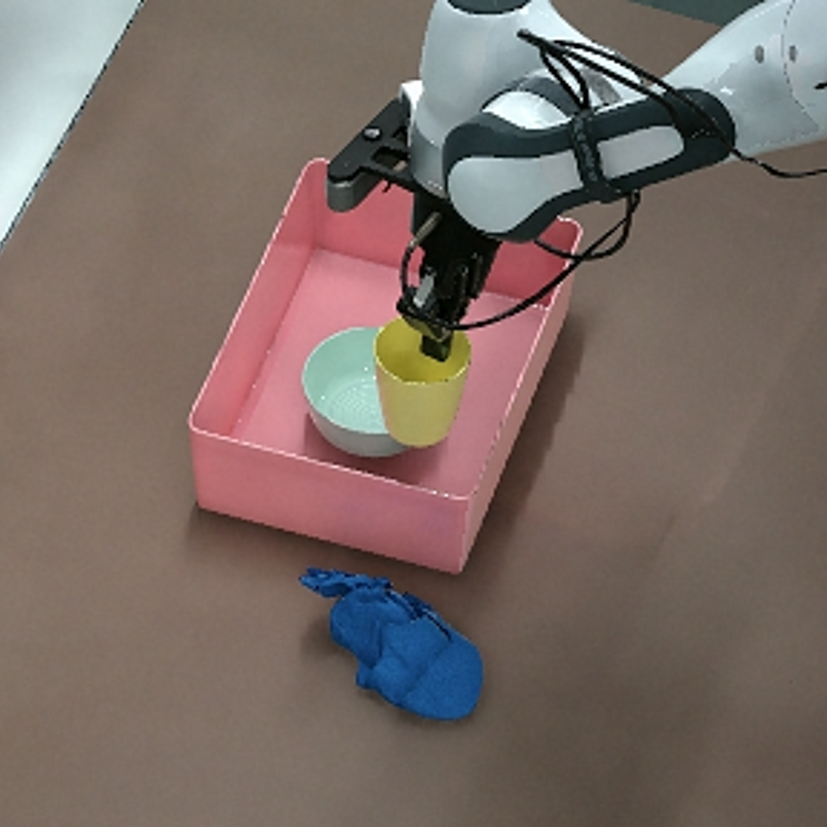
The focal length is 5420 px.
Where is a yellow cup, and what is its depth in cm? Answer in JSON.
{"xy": [409, 391], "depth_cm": 419.9}
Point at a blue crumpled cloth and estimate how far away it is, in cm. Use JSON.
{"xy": [389, 656], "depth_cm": 426.2}
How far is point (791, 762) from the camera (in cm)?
422.6
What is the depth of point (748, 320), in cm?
454.0
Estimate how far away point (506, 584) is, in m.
4.350
